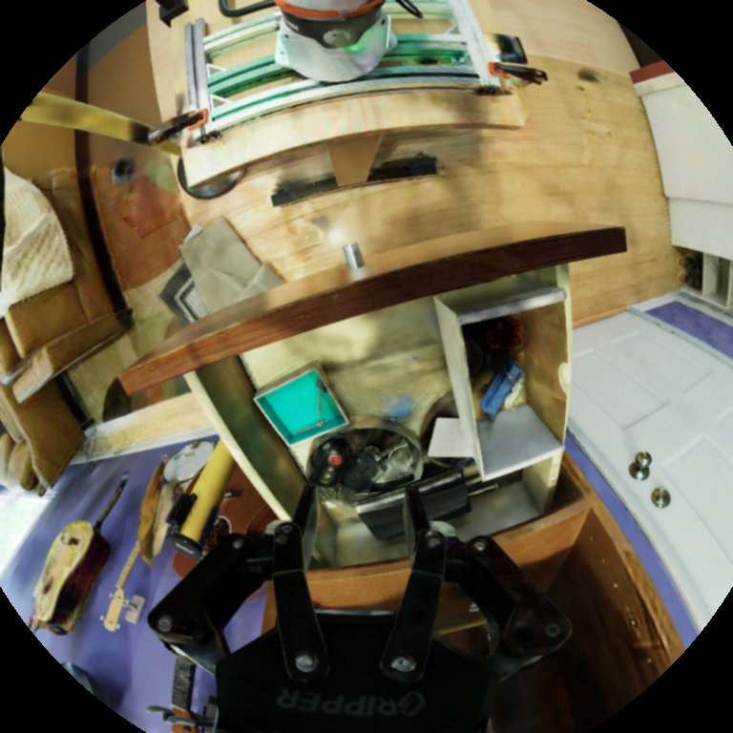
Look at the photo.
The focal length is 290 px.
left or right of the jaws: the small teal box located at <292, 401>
Left

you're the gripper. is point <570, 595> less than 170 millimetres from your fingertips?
No

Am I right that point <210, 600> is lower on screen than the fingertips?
Yes

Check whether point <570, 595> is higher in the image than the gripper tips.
No

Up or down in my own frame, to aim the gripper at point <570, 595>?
Down

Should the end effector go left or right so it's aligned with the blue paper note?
Right

